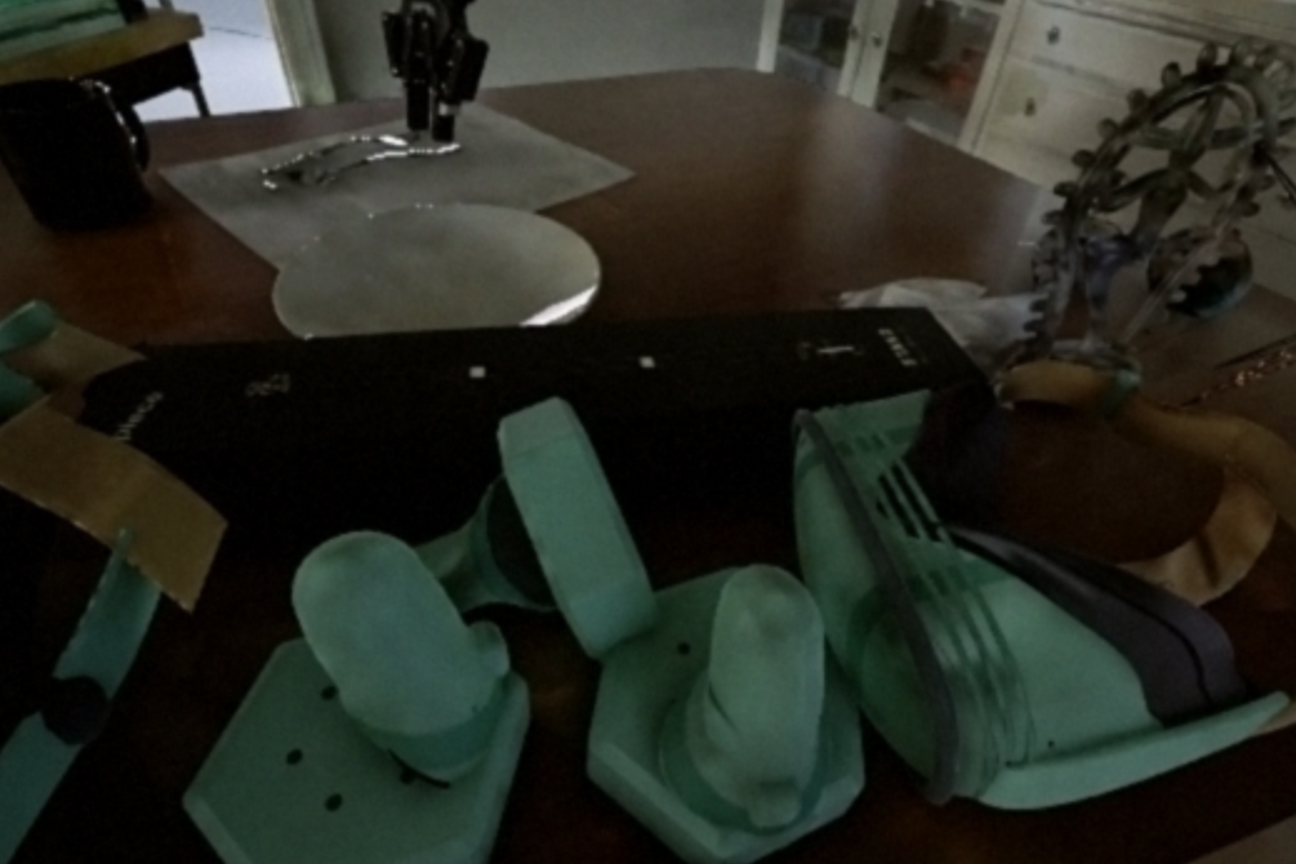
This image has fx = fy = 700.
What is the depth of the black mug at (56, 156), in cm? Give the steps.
Actual size ≈ 11.7 cm
Edge pixels: (12, 181), (135, 112)
Apparent size = sqrt((135 - 12)^2 + (181 - 112)^2) = 141 px
Depth = focal length * actual size / apparent size = 700 * 11.7 / 141 = 58.1 cm
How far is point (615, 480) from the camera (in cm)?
36.6
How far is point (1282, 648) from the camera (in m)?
0.34
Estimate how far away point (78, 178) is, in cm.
53.6
